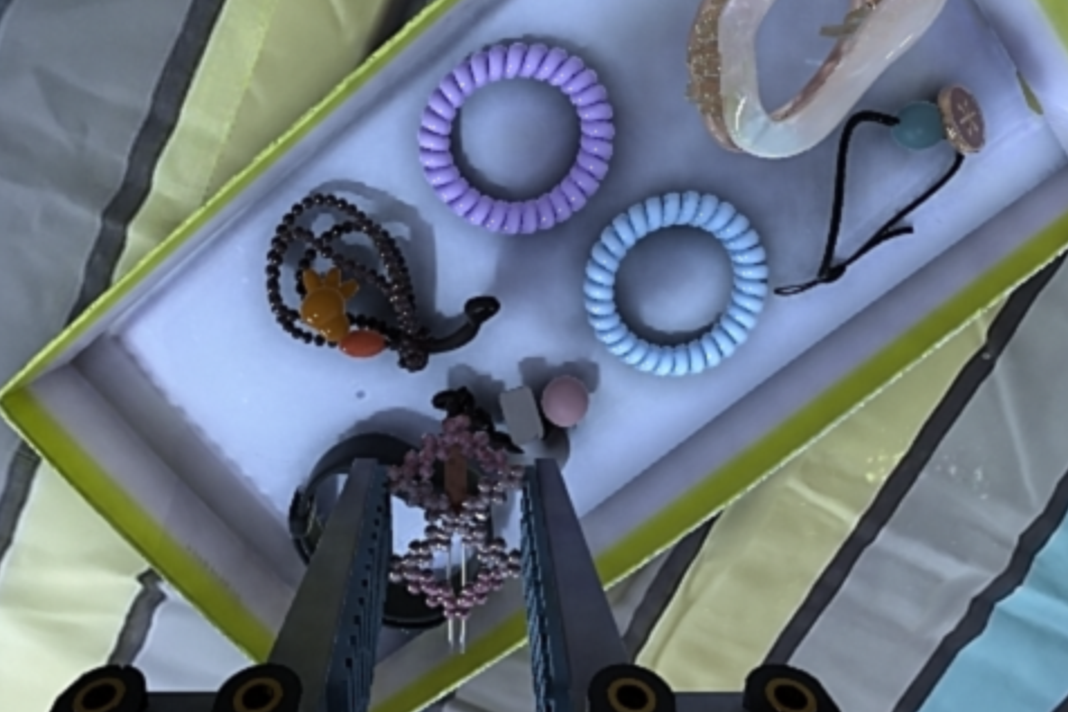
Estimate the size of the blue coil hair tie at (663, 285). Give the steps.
True size: about 5.4 cm
Edge pixels: (585, 295), (767, 272)
Apparent size = sqrt((767 - 585)^2 + (295 - 272)^2) = 183 px
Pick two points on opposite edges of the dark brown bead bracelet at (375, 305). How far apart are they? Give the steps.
True size: about 6.1 cm
Edge pixels: (273, 237), (447, 352)
Apparent size = sqrt((447 - 273)^2 + (352 - 237)^2) = 209 px
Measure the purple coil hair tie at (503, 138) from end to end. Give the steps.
True size: about 5.5 cm
Edge pixels: (417, 138), (612, 138)
Apparent size = 612 - 417 = 195 px
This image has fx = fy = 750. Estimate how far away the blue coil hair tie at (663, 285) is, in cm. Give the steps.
Depth = focal length * true size / apparent size = 750 * 5.4 / 183 = 22.1 cm
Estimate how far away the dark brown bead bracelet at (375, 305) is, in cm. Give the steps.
Depth = focal length * true size / apparent size = 750 * 6.1 / 209 = 21.9 cm
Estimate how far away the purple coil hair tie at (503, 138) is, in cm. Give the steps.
Depth = focal length * true size / apparent size = 750 * 5.5 / 195 = 21.2 cm
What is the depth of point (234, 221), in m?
0.225
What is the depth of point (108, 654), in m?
0.260
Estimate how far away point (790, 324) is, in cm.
23.5
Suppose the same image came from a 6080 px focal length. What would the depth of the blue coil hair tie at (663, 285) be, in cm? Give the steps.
Depth = focal length * true size / apparent size = 6080 * 5.4 / 183 = 179.4 cm
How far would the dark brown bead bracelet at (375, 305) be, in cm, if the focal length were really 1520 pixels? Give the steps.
Depth = focal length * true size / apparent size = 1520 * 6.1 / 209 = 44.4 cm
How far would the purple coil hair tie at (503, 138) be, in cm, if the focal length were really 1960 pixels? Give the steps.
Depth = focal length * true size / apparent size = 1960 * 5.5 / 195 = 55.3 cm
